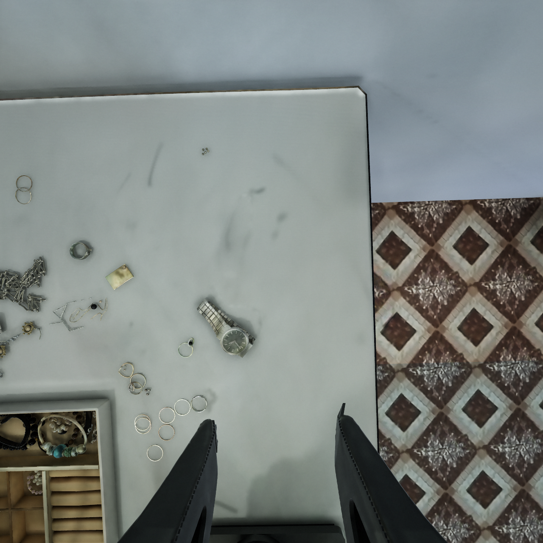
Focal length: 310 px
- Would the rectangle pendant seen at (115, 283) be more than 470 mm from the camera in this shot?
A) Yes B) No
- B
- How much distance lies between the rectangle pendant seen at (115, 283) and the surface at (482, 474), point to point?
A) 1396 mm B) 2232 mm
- A
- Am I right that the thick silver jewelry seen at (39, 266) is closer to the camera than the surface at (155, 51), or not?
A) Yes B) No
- B
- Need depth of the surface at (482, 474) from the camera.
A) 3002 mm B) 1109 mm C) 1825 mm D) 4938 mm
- B
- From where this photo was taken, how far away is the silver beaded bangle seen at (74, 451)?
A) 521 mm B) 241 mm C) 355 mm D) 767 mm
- C
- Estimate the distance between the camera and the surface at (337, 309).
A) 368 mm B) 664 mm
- A
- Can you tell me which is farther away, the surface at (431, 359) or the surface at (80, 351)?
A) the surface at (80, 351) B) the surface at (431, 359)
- B
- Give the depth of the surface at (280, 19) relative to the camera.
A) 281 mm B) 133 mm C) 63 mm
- A
